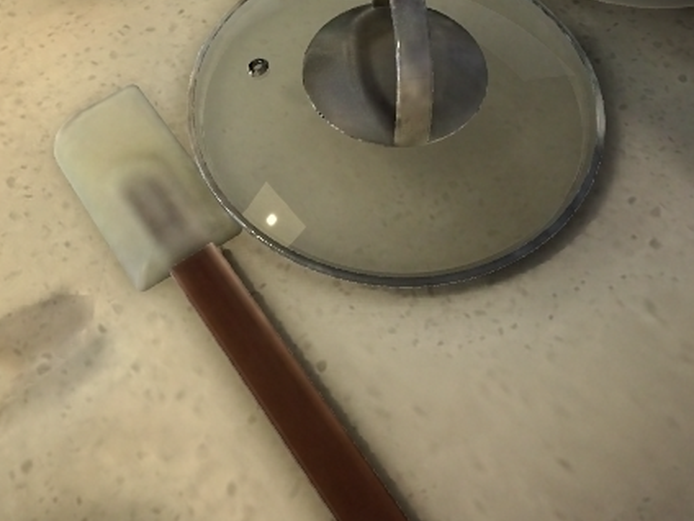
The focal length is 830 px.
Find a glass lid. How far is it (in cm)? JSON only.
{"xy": [333, 154], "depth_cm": 31.9}
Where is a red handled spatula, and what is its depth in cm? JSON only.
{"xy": [102, 156], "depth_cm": 35.0}
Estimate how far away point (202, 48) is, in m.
0.37
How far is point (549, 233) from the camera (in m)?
0.31
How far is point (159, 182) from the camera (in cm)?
33.9
